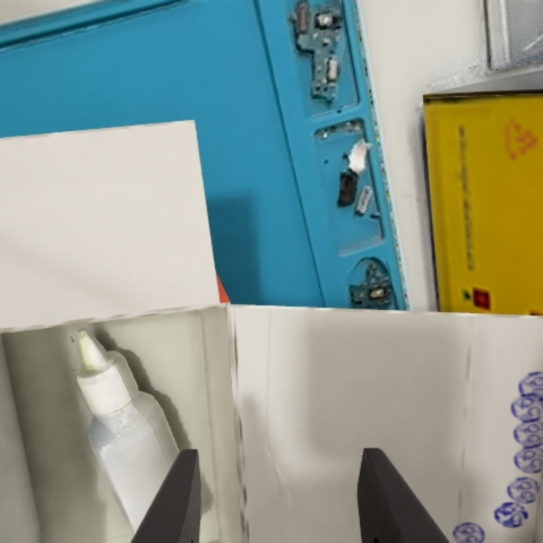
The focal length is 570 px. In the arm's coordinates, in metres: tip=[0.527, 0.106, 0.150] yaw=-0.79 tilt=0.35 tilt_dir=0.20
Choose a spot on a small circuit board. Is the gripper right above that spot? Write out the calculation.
Small circuit board: pixel (326, 33)
Spot straight below the gripper: (194, 250)
Offset right in the image ≈ 0.059 m
Offset up in the image ≈ 0.092 m
Image right, in the arm's axes = (cos(yaw), sin(yaw)) = (cos(-0.79), sin(-0.79)) = (0.704, -0.710)
Image up, in the arm's axes = (-sin(yaw), cos(yaw)) = (0.710, 0.704)
Move = offset right × image right + offset up × image up = 0.059 × (0.704, -0.710) + 0.092 × (0.710, 0.704) = (0.107, 0.023) m
Goal = tip + move = (0.527, 0.106) + (0.107, 0.023) = (0.634, 0.129) m
Distance to move = √(0.107² + 0.023²) = 0.109 m
Lined up (within 0.02 m)? 0.109 ≥ 0.02, so no
